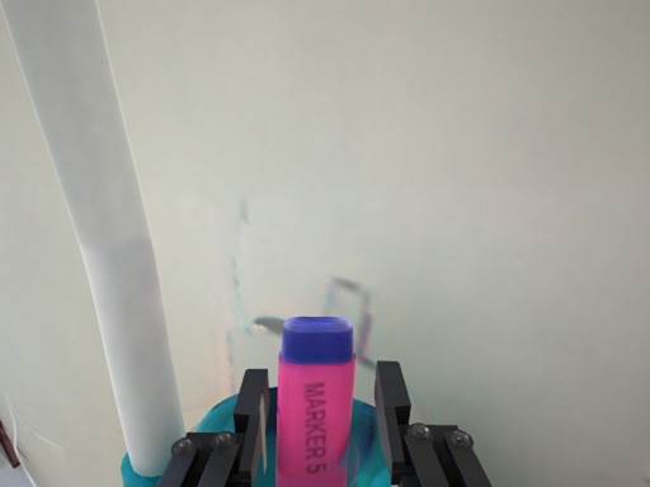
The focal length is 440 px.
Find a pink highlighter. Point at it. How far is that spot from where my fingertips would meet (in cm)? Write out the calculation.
Where the fingertips would meet: at (321, 385), depth ≈ 14.4 cm
Pink highlighter: at (328, 415), depth ≈ 14.6 cm
Ahead = object depth - fingertip depth = 14.6 - 14.4 = 0.2 cm
Right of the fingertips ≈ 0.2 cm
Down from the fingertips ≈ 1.1 cm
Straight-line distance = √(ahead² + right² + down²) = √(0.2² + 0.2² + 1.1²) = 1.1 cm
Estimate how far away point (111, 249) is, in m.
0.106
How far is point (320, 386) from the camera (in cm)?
14.3
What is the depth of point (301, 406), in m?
0.145
